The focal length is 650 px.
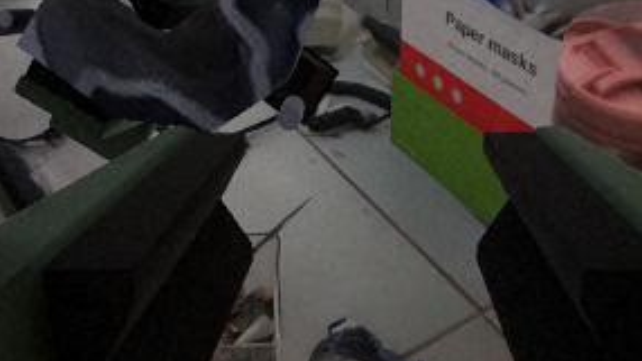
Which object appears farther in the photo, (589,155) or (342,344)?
(342,344)

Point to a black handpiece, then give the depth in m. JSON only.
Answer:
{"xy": [19, 196], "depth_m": 0.560}

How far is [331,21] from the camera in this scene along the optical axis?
2.487 ft

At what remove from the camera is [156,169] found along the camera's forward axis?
0.267 ft

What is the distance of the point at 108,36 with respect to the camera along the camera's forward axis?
0.476 feet

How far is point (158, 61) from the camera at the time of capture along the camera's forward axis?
5.75 inches

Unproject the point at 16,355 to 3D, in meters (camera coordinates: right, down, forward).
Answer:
(-0.023, 0.013, 0.050)

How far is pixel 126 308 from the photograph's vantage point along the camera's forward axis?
0.178 feet

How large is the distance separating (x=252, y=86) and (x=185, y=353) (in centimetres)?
8.5

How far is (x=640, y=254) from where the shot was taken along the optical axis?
5.3cm

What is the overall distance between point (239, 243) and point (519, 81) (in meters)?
0.398

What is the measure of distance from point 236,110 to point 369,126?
20.32 inches

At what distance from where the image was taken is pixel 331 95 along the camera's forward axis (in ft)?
2.272

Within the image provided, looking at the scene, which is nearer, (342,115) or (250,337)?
(250,337)

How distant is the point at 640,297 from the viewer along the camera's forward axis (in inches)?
1.99

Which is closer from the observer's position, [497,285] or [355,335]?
[497,285]

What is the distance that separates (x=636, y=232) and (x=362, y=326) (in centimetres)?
40.5

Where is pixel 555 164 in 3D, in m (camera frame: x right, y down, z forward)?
(0.029, -0.002, 0.079)
